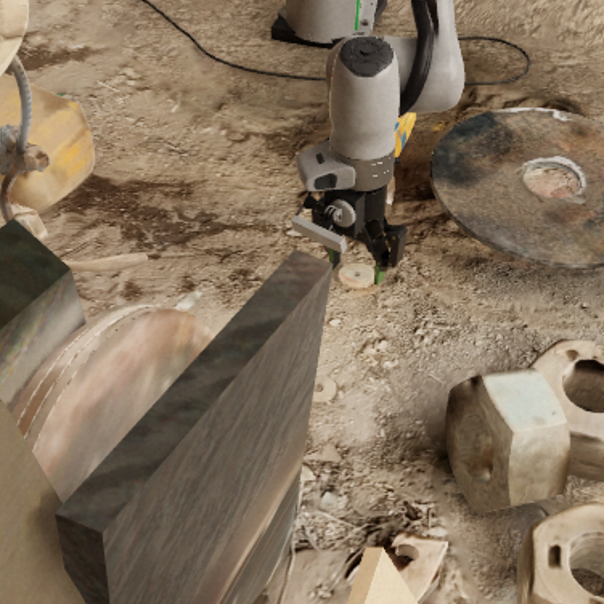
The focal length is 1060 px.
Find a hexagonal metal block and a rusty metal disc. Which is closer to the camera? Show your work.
Hexagonal metal block: pixel (500, 447), depth ≈ 118.5 cm
Rusty metal disc: pixel (476, 148), depth ≈ 164.3 cm
Comparison: 118.5 < 164.3
Closer to the camera: hexagonal metal block
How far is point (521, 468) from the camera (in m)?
1.184
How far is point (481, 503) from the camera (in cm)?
125.0
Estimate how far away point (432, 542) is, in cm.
120.2
